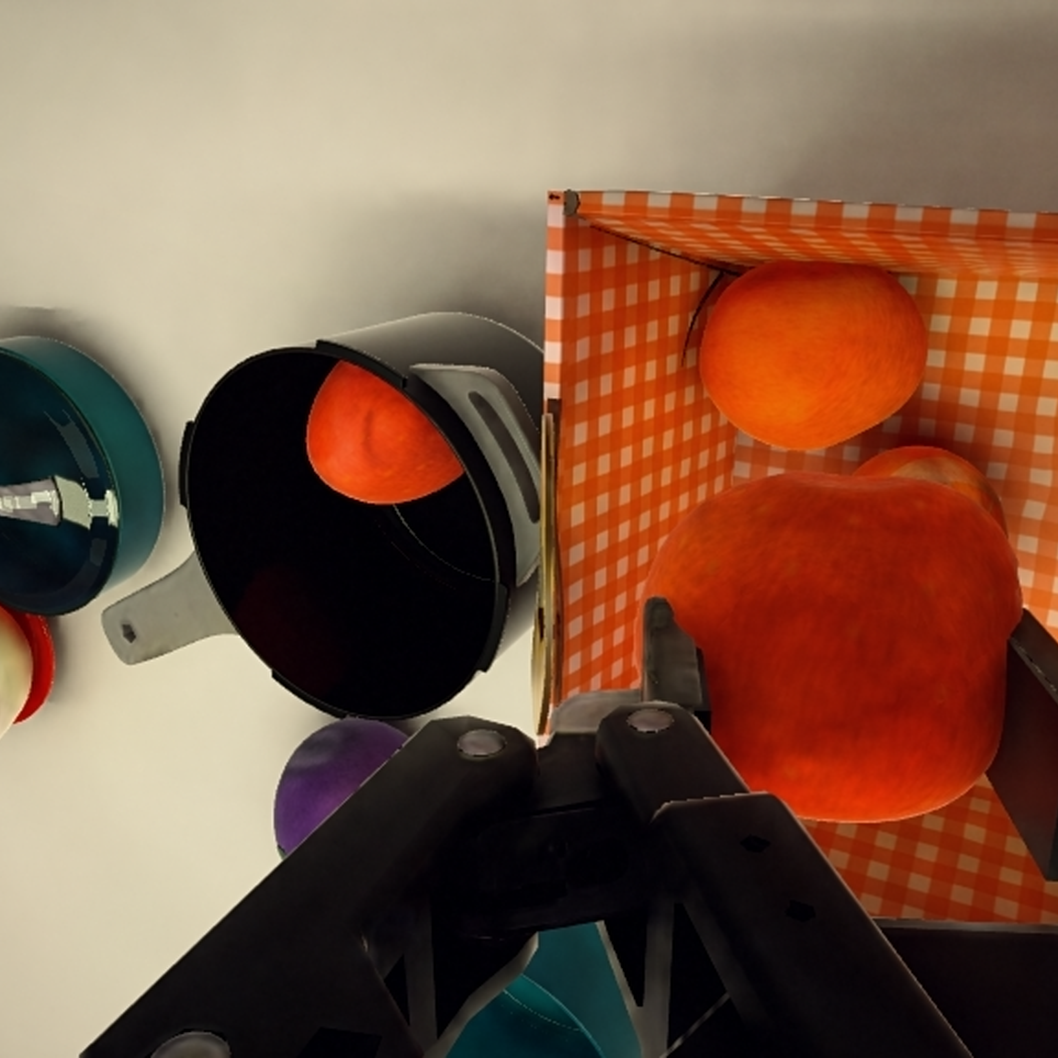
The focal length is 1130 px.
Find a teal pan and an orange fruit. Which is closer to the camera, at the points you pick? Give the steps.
Teal pan: at (144, 520), depth ~ 44.6 cm
Orange fruit: at (810, 351), depth ~ 28.3 cm
Compare the depths: 28.3 < 44.6
Answer: orange fruit
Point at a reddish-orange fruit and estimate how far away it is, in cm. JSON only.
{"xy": [910, 585], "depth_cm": 14.3}
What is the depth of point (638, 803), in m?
0.109
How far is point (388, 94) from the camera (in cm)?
36.7
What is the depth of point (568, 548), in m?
0.288
